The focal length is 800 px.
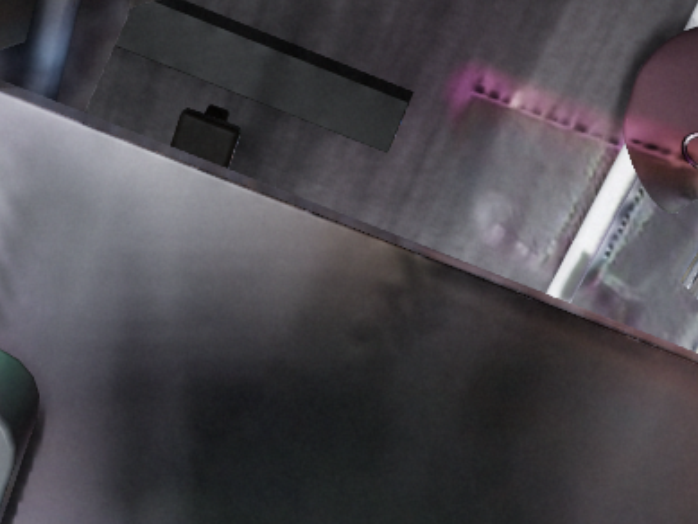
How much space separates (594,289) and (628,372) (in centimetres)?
95.5

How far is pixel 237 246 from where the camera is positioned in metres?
0.130

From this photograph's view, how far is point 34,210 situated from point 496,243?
0.934m

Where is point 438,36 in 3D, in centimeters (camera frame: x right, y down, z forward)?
(10.1, -26.0, 94.0)

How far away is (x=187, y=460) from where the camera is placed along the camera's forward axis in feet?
0.472

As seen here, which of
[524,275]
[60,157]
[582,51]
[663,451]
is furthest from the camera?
[524,275]

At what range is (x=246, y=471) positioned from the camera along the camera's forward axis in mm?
145

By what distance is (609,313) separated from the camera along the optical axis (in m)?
1.070

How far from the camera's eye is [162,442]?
0.143 m

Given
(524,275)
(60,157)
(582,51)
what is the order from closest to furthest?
(60,157), (582,51), (524,275)

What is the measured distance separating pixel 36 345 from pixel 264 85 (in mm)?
751

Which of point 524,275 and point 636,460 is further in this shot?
point 524,275

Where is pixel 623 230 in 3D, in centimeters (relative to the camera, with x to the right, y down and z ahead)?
(33.5, -3.9, 103.1)

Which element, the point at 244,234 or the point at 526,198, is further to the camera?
the point at 526,198

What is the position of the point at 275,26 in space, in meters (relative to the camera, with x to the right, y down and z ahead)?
(-0.087, -0.276, 0.927)

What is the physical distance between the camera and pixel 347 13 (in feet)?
3.039

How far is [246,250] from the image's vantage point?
0.427ft

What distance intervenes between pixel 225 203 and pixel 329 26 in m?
0.846

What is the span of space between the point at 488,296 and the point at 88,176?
2.69 inches

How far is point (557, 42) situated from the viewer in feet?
3.110

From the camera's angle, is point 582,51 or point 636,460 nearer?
point 636,460

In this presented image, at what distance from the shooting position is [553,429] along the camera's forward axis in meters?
0.144
